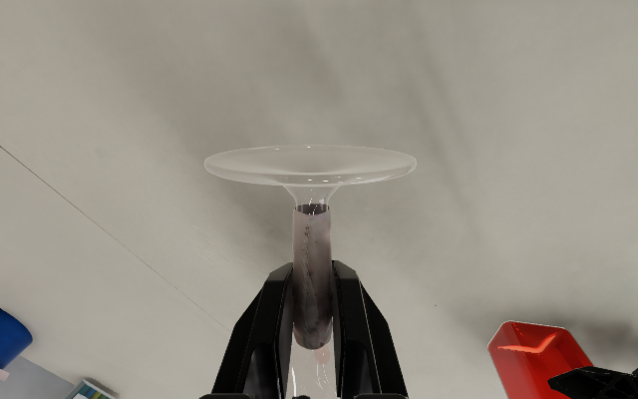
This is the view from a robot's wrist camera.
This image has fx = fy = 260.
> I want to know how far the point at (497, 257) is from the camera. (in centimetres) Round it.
18 cm.
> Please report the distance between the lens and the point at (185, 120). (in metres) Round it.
0.16 m.
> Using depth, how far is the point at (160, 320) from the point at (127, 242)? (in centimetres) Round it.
12 cm.
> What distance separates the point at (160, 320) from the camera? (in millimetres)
290 mm.
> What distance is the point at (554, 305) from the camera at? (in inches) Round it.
8 in.
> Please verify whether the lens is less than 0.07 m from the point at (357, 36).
No.
